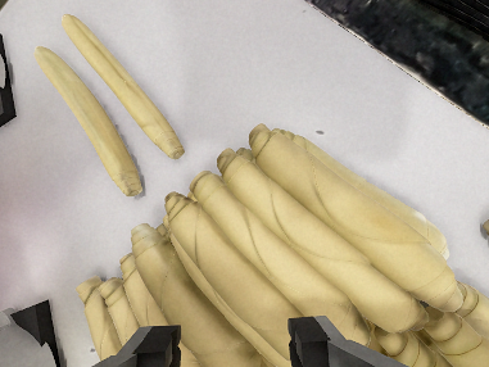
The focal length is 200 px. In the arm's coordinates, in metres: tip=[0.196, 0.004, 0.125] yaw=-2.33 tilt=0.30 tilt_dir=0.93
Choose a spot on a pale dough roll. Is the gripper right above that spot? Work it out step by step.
Pale dough roll: pixel (383, 250)
Going straight down, the gripper lands at: (264, 271)
Gap right in the image: about 0.081 m
Gap up in the image: about 0.019 m
Image right, in the arm's axes = (cos(yaw), sin(yaw)) = (cos(-2.33), sin(-2.33)) = (-0.688, -0.725)
Image up, in the arm's axes = (-sin(yaw), cos(yaw)) = (0.725, -0.688)
Move = gap right * image right + gap up * image up = 0.081 * (-0.688, -0.725) + 0.019 * (0.725, -0.688) = (-0.042, -0.072) m
Target = tip + move = (0.196, 0.004) + (-0.042, -0.072) = (0.154, -0.068) m
Length of the move = sqrt((-0.042)^2 + (-0.072)^2) = 0.083 m
Lined up (within 0.02 m)? 0.083 >= 0.02, so no
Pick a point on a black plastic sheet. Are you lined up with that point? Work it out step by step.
Black plastic sheet: pixel (487, 64)
Going straight down, the gripper lands at: (264, 271)
Gap right in the image: about 0.195 m
Gap up in the image: about 0.166 m
Image right, in the arm's axes = (cos(yaw), sin(yaw)) = (cos(-2.33), sin(-2.33)) = (-0.688, -0.725)
Image up, in the arm's axes = (-sin(yaw), cos(yaw)) = (0.725, -0.688)
Move = gap right * image right + gap up * image up = 0.195 * (-0.688, -0.725) + 0.166 * (0.725, -0.688) = (-0.014, -0.256) m
Target = tip + move = (0.196, 0.004) + (-0.014, -0.256) = (0.182, -0.252) m
Length of the move = sqrt((-0.014)^2 + (-0.256)^2) = 0.256 m
Lined up (within 0.02 m)? 0.256 >= 0.02, so no
